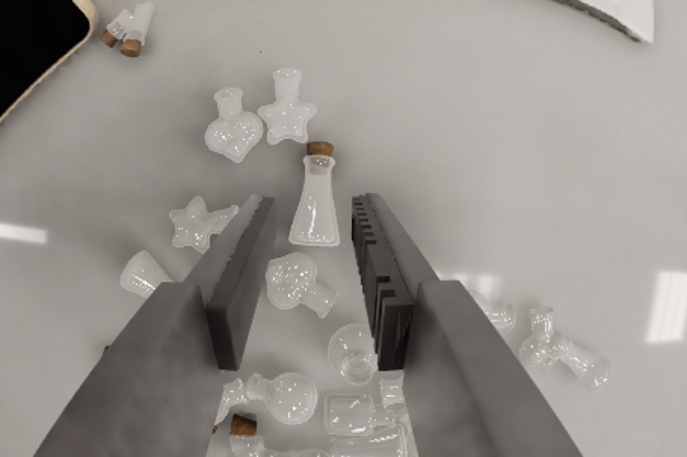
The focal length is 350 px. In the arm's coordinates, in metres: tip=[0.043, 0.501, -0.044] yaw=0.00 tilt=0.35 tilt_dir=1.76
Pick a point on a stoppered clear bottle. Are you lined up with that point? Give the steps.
Stoppered clear bottle: pixel (317, 213)
Going straight down, the gripper lands at: (317, 216)
Error right in the image ≈ 0.000 m
Error up in the image ≈ 0.001 m
Image right, in the arm's axes = (cos(yaw), sin(yaw)) = (cos(0.00), sin(0.00)) = (1.000, 0.000)
Image up, in the arm's axes = (-sin(yaw), cos(yaw)) = (0.000, 1.000)
Move = error right * image right + error up * image up = 0.000 * (1.000, 0.000) + 0.001 * (0.000, 1.000) = (0.000, 0.001) m
New position = tip + move = (0.043, 0.501) + (0.000, 0.001) = (0.043, 0.502) m
Distance to move = sqrt(0.000^2 + 0.001^2) = 0.001 m
Lined up (within 0.02 m)? 0.001 < 0.02, so yes
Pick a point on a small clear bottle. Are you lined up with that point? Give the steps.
Small clear bottle: pixel (295, 113)
Going straight down, the gripper lands at: (317, 216)
Error right in the image ≈ -0.007 m
Error up in the image ≈ 0.033 m
Image right, in the arm's axes = (cos(yaw), sin(yaw)) = (cos(0.00), sin(0.00)) = (1.000, 0.000)
Image up, in the arm's axes = (-sin(yaw), cos(yaw)) = (0.000, 1.000)
Move = error right * image right + error up * image up = -0.007 * (1.000, 0.000) + 0.033 * (0.000, 1.000) = (-0.007, 0.033) m
New position = tip + move = (0.043, 0.501) + (-0.007, 0.033) = (0.036, 0.534) m
Distance to move = sqrt((-0.007)^2 + 0.033^2) = 0.034 m
Lined up (within 0.02 m)? 0.034 >= 0.02, so no
